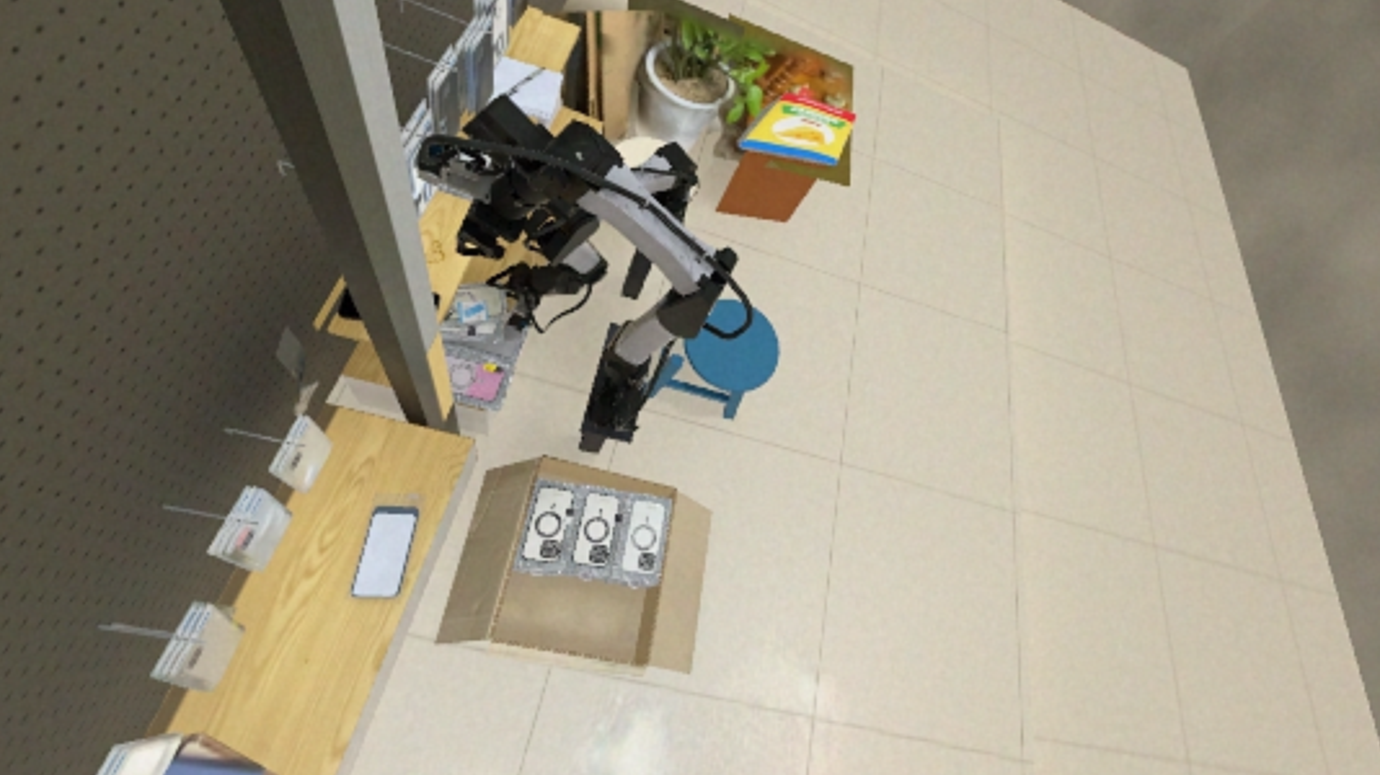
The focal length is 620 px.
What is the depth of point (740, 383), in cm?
158.3
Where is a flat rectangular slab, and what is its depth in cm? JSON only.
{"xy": [373, 559], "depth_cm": 114.0}
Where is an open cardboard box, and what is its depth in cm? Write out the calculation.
Position in the image: (520, 618)
Edge pixels: (465, 543), (700, 600)
Apparent size = √((700 - 465)² + (600 - 543)²) = 242 px
Real size ≈ 54.0 cm
Distance = focal length × real size / apparent size = 620 × 54.0 / 242 = 138.3 cm
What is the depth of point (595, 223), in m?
1.14
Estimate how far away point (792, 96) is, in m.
1.89
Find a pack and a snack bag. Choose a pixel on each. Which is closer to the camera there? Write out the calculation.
Pack: at (644, 546), depth ≈ 138.0 cm
Snack bag: at (794, 122), depth ≈ 182.4 cm
Depths: 138.0 < 182.4
Closer to the camera: pack
